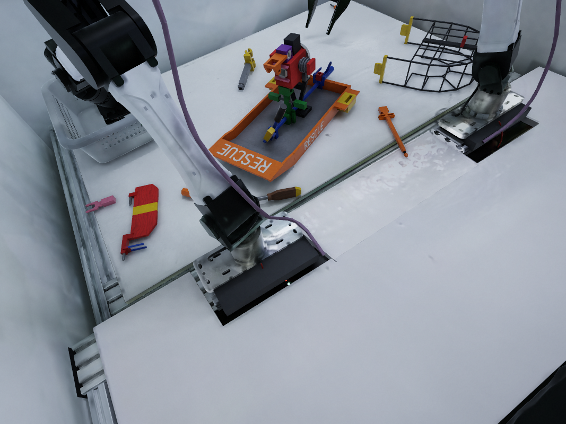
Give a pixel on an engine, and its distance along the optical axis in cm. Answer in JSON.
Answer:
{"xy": [296, 59], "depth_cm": 68.5}

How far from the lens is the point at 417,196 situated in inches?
25.64

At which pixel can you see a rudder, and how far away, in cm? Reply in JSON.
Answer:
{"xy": [143, 227], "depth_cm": 65.4}

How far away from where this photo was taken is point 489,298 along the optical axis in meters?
0.52

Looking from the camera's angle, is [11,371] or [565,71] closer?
[11,371]

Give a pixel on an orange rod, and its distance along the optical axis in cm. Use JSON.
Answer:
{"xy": [386, 116], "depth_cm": 78.9}

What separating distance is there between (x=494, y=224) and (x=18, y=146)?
113.3 cm

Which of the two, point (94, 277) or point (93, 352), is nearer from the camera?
point (93, 352)

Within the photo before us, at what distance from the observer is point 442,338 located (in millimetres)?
494

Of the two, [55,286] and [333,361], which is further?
[55,286]

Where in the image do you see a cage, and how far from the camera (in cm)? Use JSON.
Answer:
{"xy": [404, 28], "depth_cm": 96.1}

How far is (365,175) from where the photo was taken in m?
0.70

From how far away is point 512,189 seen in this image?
64.2 cm

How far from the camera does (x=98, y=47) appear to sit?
35.7 cm

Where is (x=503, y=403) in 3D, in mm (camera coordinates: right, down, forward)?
(299, 261, 441)

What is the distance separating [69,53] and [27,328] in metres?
0.41

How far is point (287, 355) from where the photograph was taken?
19.50 inches

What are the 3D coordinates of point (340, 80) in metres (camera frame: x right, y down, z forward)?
(0.164, -0.381, 0.914)

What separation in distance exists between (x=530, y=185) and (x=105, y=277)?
34.25 inches

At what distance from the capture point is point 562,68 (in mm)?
843

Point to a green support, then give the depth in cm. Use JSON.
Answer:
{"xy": [287, 100], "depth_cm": 75.7}

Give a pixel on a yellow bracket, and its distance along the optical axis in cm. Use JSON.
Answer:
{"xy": [251, 67], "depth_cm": 96.1}

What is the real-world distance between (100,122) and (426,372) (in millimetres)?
994
